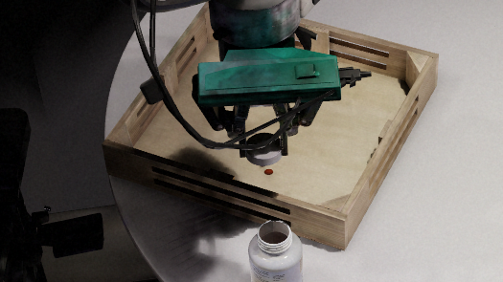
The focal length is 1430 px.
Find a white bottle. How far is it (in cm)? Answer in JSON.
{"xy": [269, 265], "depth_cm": 146.2}
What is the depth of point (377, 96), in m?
1.71
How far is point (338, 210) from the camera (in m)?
1.53
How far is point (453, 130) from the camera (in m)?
1.67
